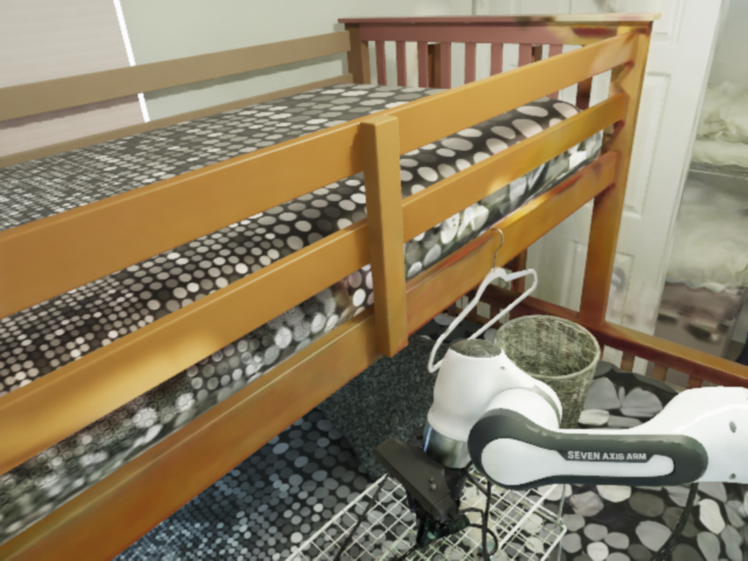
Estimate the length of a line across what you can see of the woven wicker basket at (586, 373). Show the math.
True size ≈ 28.6 cm
Edge pixels: (524, 315), (586, 394)
Size in the image = √((586 − 524)² + (394 − 315)²) = 100 px
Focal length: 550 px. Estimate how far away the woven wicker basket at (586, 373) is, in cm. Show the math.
Distance = focal length × true size / size in the image = 550 × 28.6 / 100 = 157.3 cm
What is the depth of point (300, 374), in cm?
79.9
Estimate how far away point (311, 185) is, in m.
0.71
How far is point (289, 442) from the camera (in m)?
1.66
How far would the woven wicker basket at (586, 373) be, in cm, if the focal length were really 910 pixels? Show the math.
Distance = focal length × true size / size in the image = 910 × 28.6 / 100 = 260.3 cm
